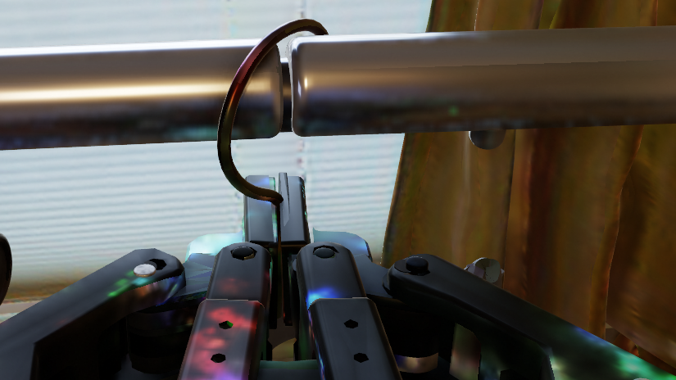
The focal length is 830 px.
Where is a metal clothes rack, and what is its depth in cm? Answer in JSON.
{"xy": [569, 84], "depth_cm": 17.7}
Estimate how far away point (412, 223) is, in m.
1.24
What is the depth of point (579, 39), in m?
0.18
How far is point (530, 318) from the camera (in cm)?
14.8
